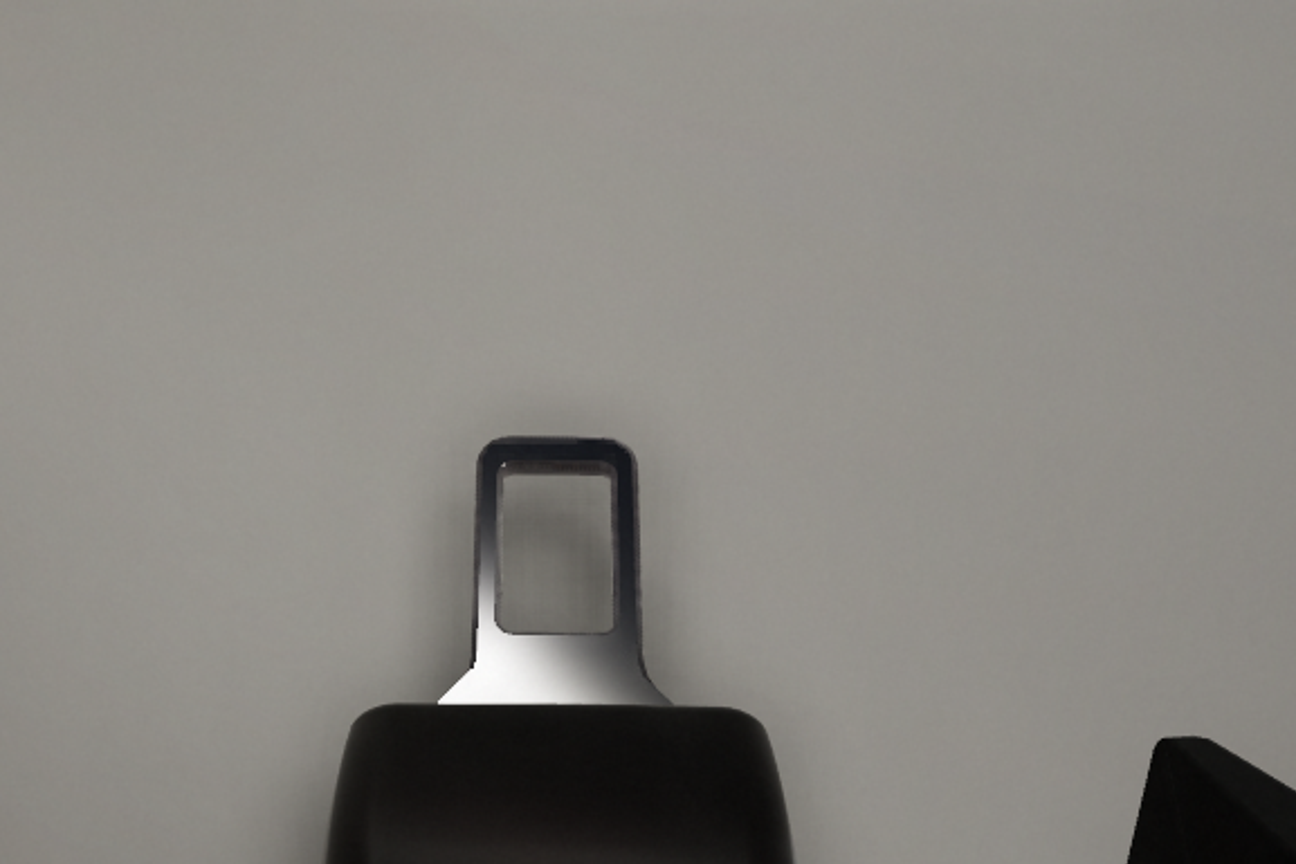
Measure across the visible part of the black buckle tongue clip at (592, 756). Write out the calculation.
True size: about 4.5 cm
Opposite edges: (341, 756), (774, 756)
Size in the image = 774 - 341 = 433 px
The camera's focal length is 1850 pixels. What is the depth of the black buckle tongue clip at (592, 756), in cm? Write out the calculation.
Depth = focal length * true size / size in the image = 1850 * 4.5 / 433 = 19.2 cm
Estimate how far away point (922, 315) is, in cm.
25.6
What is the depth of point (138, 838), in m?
0.22
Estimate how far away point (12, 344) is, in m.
0.26
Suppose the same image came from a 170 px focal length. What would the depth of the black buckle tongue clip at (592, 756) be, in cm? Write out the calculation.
Depth = focal length * true size / size in the image = 170 * 4.5 / 433 = 1.8 cm
